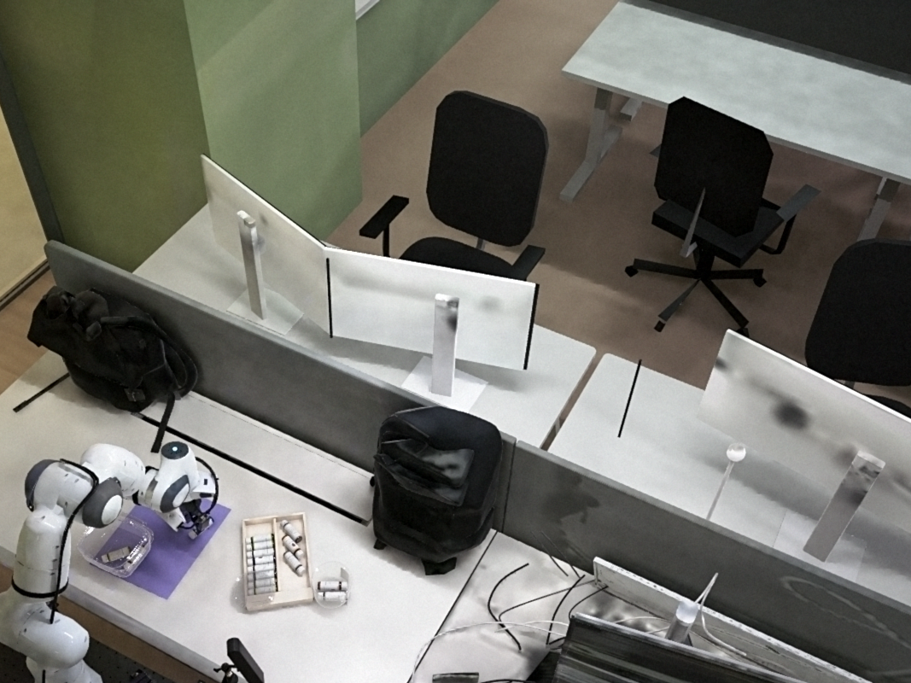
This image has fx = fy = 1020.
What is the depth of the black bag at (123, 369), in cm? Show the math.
True size ≈ 48.5 cm
Edges: (34, 343), (191, 390)
Size in the image = √((191 - 34)² + (390 - 343)²) = 164 px
Depth = focal length × true size / size in the image = 1020 × 48.5 / 164 = 301.6 cm
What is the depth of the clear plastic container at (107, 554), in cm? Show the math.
True size ≈ 17.3 cm
Edges: (98, 566), (132, 515)
Size in the image = √((132 - 98)² + (566 - 515)²) = 61 px
Depth = focal length × true size / size in the image = 1020 × 17.3 / 61 = 289.3 cm
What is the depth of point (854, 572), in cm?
288.4
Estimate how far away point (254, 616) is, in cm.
274.5
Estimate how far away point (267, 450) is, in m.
3.103
